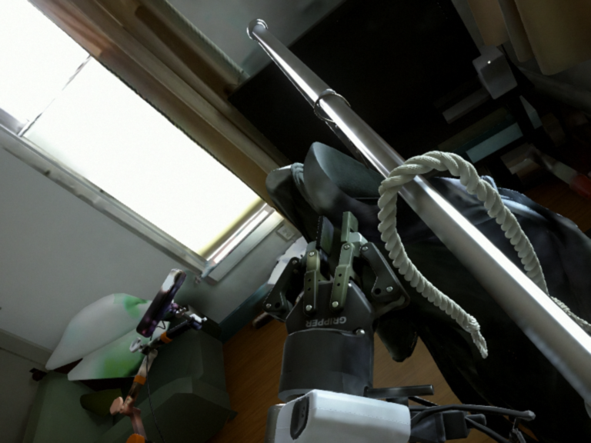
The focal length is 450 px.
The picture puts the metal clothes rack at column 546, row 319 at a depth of 19.2 centimeters.
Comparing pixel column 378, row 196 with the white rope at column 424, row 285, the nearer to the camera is the white rope at column 424, row 285.
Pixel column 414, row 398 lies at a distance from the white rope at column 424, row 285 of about 10.6 centimeters.
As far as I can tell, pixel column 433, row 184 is 45.7 centimeters from the camera.
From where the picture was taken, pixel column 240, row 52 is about 212.6 centimeters away.
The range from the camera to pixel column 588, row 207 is 194.5 centimeters.
